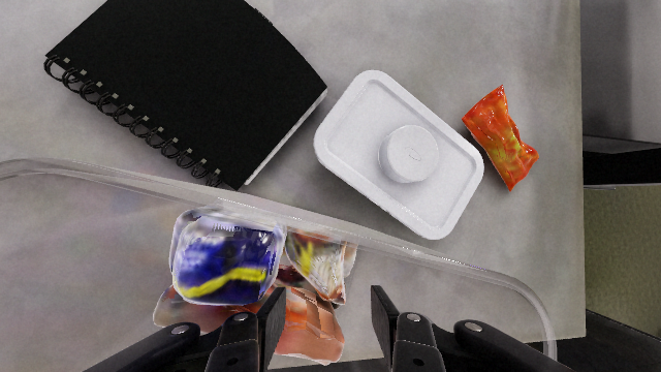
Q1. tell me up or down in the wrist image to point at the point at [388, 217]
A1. Up.

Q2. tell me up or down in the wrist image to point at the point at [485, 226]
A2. Up.

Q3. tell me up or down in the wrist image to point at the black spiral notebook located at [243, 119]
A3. Up.

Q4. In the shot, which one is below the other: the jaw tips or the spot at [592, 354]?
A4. The spot at [592, 354].

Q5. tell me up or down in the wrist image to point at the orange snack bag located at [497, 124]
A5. Up.

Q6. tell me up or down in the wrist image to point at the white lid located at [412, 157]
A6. Up.

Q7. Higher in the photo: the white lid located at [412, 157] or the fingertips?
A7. The white lid located at [412, 157].

